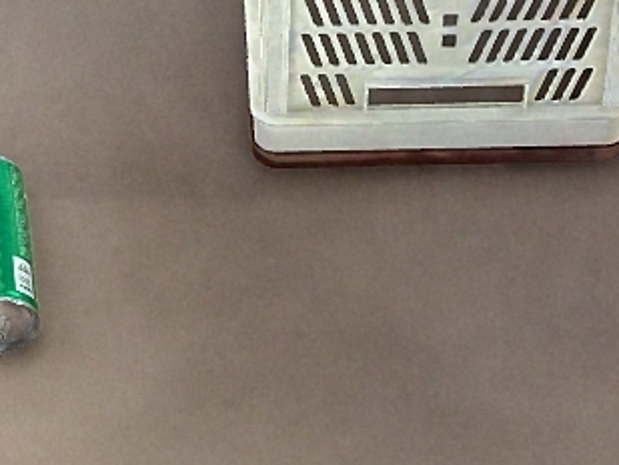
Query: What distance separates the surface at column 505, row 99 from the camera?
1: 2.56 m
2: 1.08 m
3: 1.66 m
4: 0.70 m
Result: 1: 2.56 m
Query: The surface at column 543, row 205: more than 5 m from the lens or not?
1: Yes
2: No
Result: 2: No
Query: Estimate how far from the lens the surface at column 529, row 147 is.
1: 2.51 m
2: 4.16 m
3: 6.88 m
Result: 1: 2.51 m
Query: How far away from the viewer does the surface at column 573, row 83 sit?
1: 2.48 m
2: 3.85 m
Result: 1: 2.48 m
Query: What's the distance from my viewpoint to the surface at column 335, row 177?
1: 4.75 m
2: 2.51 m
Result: 2: 2.51 m
